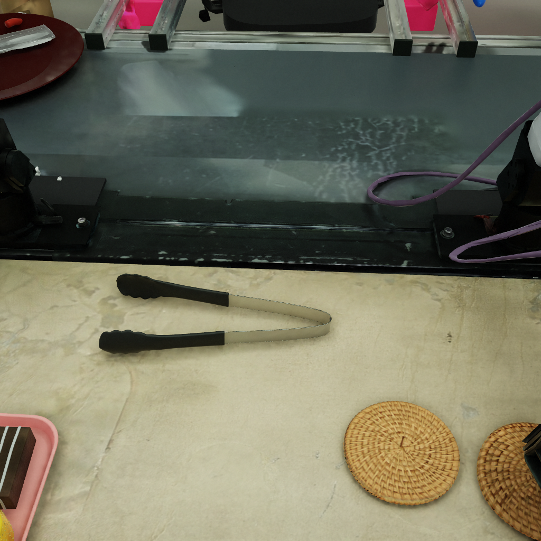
- Which sits closer to the camera, the brown woven coaster seen at <426, 464> or pixel <301, 110>, in this frame?
- Looks like the brown woven coaster seen at <426, 464>.
- Which sits closer to the camera, pixel <187, 54> or pixel <32, 398>, in this frame?
- Looks like pixel <32, 398>.
- Which sits closer to the camera, the pink tray seen at <35, 470> or pixel <19, 223>, in this frame?
- Looks like the pink tray seen at <35, 470>.
- Which sits closer to the camera, pixel <339, 500> or pixel <530, 157>, in this frame?
- Looks like pixel <339, 500>.
- Determine the distance from pixel <19, 223> to pixel <530, 157>.
- Somewhere around 56.6 centimetres.
